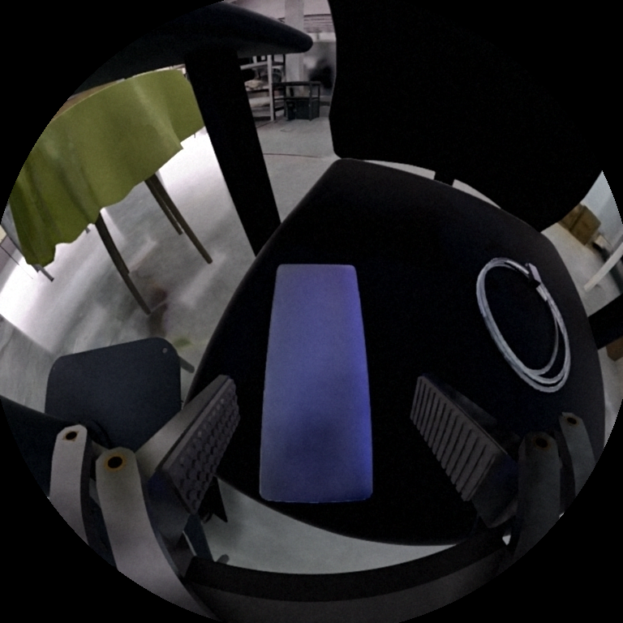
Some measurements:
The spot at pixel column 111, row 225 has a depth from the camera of 42.3 inches.
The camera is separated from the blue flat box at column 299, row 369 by 4.6 inches.
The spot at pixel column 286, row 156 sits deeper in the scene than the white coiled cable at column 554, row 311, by 50.7 inches.
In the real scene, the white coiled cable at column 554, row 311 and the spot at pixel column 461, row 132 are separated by 11.8 inches, point to point.
